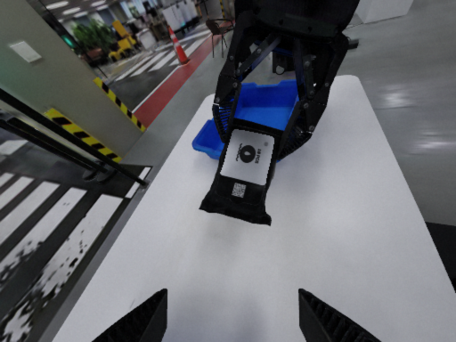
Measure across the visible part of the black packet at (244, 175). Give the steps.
Real span: about 13.0 cm
Edge pixels: (234, 218), (257, 123)
Span in pixels = sqrt((257 - 234)^2 + (218 - 123)^2) = 98 px
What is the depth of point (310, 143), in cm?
36.0
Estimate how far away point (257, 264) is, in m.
0.246
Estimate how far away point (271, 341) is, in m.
0.192
